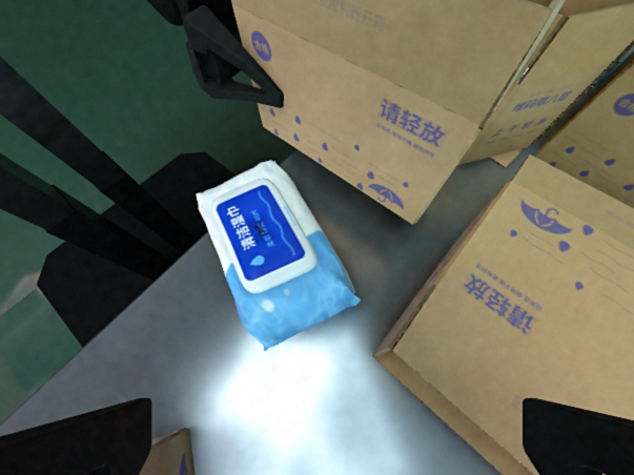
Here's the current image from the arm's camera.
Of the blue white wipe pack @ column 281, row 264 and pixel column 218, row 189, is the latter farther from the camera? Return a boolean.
true
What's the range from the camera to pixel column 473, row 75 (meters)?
approximately 0.111 meters
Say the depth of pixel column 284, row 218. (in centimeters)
approximately 23.1 centimeters
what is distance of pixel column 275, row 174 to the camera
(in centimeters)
approximately 25.5 centimeters
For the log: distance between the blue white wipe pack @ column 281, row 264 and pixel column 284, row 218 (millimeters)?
approximately 44 millimeters
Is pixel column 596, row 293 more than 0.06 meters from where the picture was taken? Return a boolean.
true
